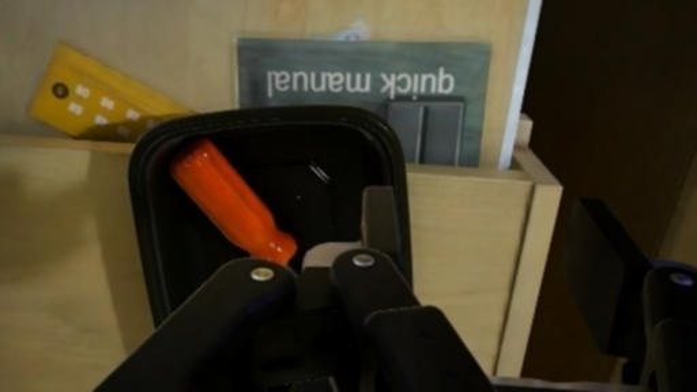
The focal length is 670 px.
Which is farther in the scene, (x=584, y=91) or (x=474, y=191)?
(x=584, y=91)

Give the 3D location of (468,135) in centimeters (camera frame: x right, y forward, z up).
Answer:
(7.7, 43.0, 3.9)

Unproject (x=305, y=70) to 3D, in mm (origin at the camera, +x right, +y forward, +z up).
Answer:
(-26, 410, 77)

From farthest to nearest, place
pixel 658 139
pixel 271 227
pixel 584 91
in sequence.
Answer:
pixel 584 91
pixel 658 139
pixel 271 227

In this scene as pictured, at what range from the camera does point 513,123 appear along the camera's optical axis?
430 millimetres

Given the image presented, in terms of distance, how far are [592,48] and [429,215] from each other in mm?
313

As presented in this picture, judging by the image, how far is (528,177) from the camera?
41.4 cm

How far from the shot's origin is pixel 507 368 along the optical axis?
457 mm

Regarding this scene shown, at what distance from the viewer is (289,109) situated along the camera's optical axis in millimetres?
340

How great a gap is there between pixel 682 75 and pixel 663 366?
430 millimetres

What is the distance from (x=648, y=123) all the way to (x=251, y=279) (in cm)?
46.4

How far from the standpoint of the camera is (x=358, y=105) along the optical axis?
1.378 ft

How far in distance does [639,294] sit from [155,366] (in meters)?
0.090

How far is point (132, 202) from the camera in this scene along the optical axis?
356 mm

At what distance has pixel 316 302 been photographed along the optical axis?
121mm

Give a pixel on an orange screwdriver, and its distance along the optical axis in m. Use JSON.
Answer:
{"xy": [193, 164], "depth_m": 0.358}

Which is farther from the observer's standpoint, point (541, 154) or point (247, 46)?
point (541, 154)

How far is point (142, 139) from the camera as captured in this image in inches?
13.51
